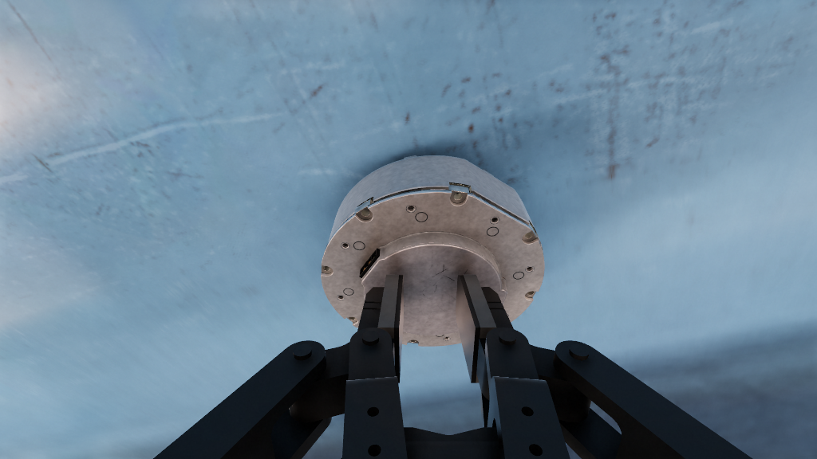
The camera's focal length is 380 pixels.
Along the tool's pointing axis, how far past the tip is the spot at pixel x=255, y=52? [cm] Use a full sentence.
Depth-wise, along the approach, the spot at pixel x=255, y=52 lies in front of the fingers by 3 centimetres.
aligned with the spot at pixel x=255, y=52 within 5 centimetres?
no
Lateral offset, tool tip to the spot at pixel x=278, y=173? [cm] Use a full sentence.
Centering the tool tip on the spot at pixel x=278, y=173 calls for a sideways translation of 7 centimetres left.
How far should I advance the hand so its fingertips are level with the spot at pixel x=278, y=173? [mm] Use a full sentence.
Measured along the approach axis, the fingertips are short of the spot at pixel x=278, y=173 by 46 millimetres.
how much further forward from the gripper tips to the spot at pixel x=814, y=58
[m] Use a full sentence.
The spot at pixel x=814, y=58 lies ahead of the gripper tips, along the gripper axis, by 0.03 metres.
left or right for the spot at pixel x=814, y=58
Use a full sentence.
To bring the tool in line with the spot at pixel x=814, y=58, nudge it right.
